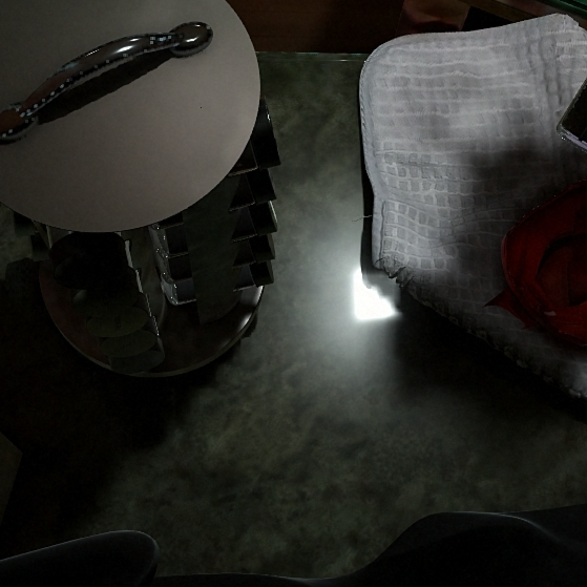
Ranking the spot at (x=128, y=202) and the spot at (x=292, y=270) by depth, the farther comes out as the spot at (x=292, y=270).
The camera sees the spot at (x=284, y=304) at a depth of 90.6 centimeters.
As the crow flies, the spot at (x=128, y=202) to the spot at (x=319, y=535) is 38.9 centimeters.
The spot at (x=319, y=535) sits 84.5 centimeters from the camera.
